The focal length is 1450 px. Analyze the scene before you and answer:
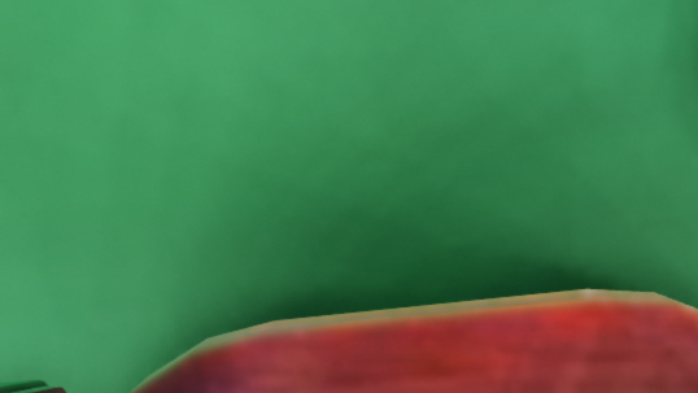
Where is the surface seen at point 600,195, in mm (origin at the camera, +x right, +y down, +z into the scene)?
(21, 0, 119)

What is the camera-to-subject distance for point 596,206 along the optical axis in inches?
4.70

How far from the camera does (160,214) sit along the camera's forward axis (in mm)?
121

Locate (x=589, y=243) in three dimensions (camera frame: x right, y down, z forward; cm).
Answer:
(2.0, 0.4, 11.9)

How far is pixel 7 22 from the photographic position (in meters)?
0.12

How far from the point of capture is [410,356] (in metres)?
0.10

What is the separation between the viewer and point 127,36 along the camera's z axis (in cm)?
12.1

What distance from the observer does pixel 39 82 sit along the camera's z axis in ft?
0.40

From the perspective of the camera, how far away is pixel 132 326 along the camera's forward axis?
0.12 m

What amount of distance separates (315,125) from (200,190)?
0.01 m

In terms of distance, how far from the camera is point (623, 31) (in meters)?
0.12

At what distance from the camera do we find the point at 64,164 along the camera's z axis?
12.2 cm

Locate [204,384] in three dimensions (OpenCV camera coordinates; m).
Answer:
(-0.010, 0.013, 0.102)
